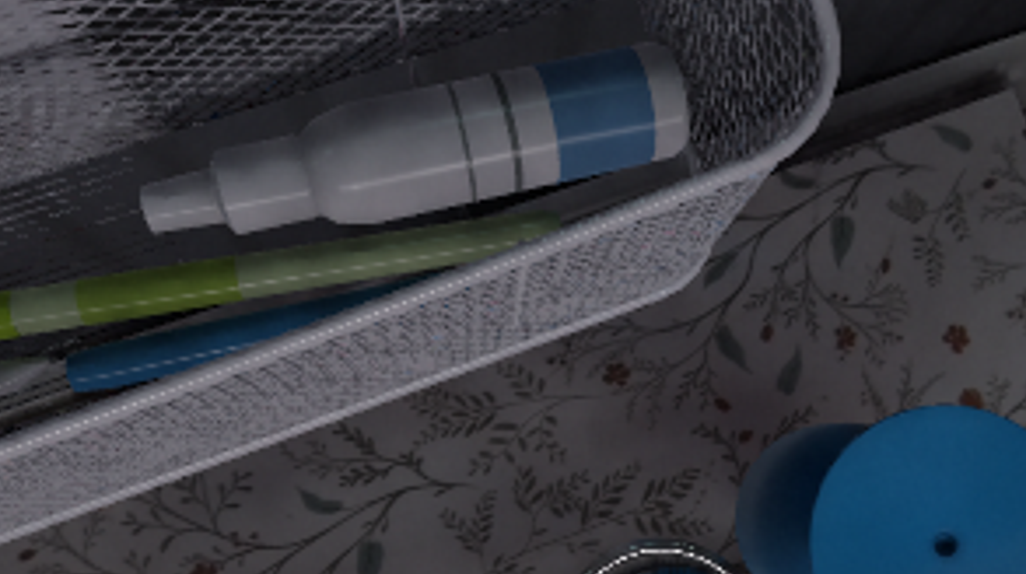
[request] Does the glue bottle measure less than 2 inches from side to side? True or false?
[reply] true
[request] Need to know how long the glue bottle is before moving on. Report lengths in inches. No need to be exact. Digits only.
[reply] 5
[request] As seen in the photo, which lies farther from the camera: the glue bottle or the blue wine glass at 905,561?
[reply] blue wine glass
